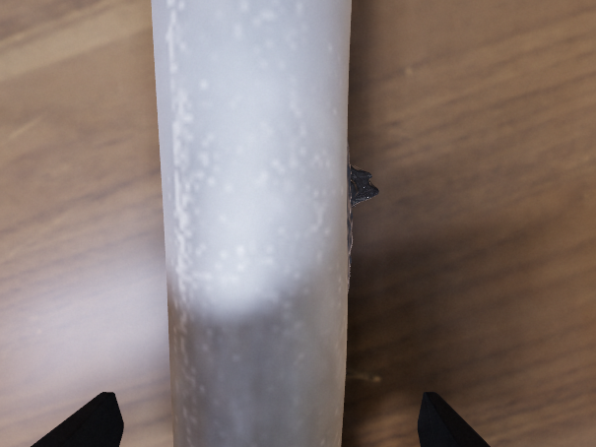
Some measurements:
depth to the surface at (469, 250): 12.2 cm
the surface at (280, 170) depth value: 7.4 cm
range to the surface at (579, 407): 13.1 cm
the surface at (488, 164) range from camera: 11.8 cm
the surface at (389, 155) depth value: 11.7 cm
the surface at (427, 149) depth value: 11.7 cm
